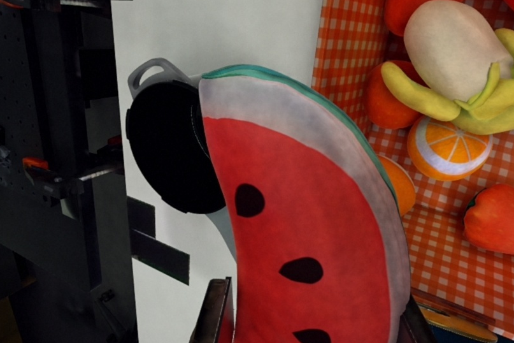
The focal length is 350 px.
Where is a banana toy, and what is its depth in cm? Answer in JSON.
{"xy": [453, 39], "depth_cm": 18.4}
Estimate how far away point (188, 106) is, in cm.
35.8
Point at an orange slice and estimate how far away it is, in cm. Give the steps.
Position in the image: (439, 143)
Endpoints: (438, 180), (455, 125)
Apparent span = sqrt((455 - 438)^2 + (180 - 125)^2) = 58 px
Physical span ≈ 3.7 cm
Depth = focal length * physical span / apparent span = 350 * 3.7 / 58 = 22.3 cm
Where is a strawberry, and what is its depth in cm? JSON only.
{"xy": [507, 217], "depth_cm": 21.8}
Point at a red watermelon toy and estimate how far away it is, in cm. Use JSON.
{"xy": [281, 141], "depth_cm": 8.1}
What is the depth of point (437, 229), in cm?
26.4
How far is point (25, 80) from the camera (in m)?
0.416
